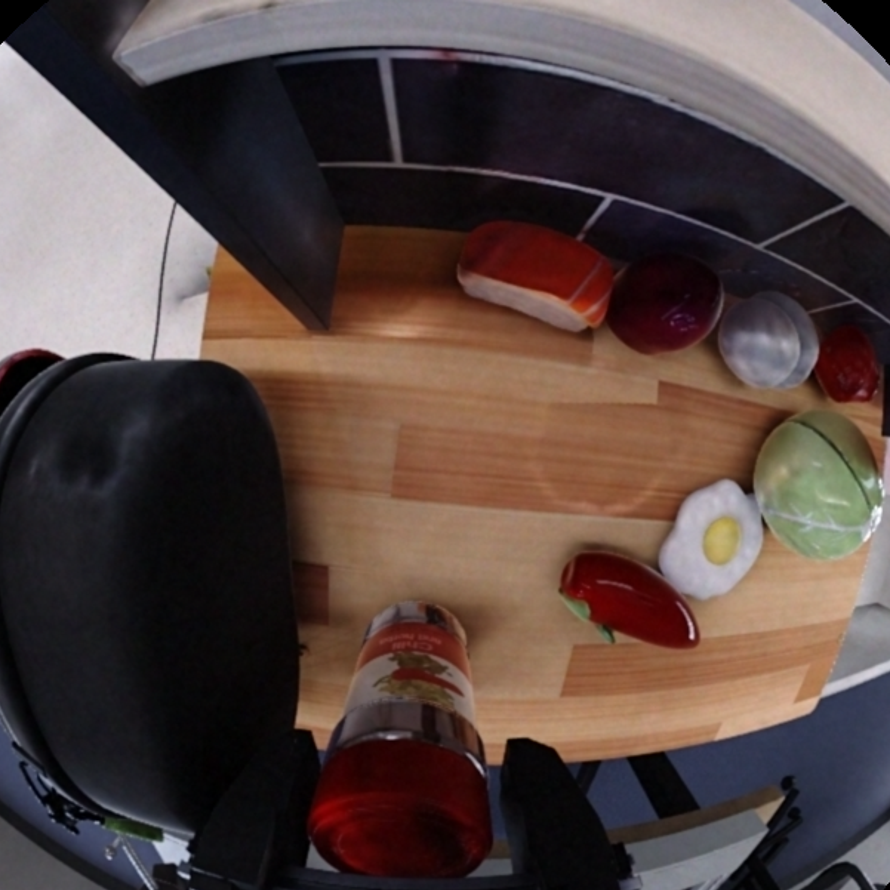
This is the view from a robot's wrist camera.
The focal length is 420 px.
[request] What's the forward offset of the toy ice cream cone near (748, 333) from the fingertips along the tool axis in inches?
[reply] 2 inches
[request] Checking alignment with the toy ice cream cone near (748, 333): does the arm go left or right?
[reply] right
[request] fingertips—the green toy cabbage near (804, 467) distance in inches?
[reply] 7 inches
[request] wrist view, how much up or down to line the jaws with the toy ice cream cone near (748, 333) in inches?
[reply] 5 inches up
[request] Can you confirm the jaws are lined up with the spot at (493, 753) to within 2 inches?
[reply] no
